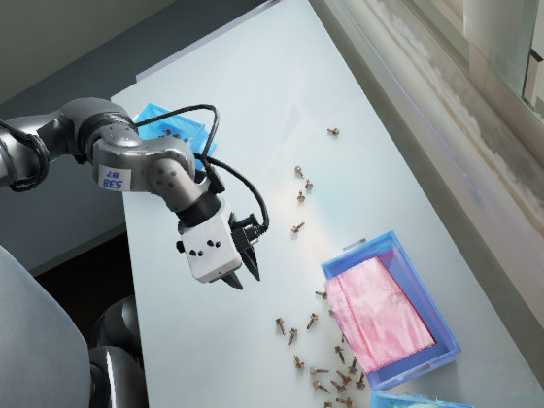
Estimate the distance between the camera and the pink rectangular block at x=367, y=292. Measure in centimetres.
46.5 centimetres
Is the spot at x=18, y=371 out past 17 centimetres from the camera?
Yes
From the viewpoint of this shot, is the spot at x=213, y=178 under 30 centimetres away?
No
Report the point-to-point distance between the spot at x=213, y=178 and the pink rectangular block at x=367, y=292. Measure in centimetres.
20.2 centimetres
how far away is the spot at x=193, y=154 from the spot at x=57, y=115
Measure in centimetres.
18.1 centimetres
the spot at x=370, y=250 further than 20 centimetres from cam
Yes
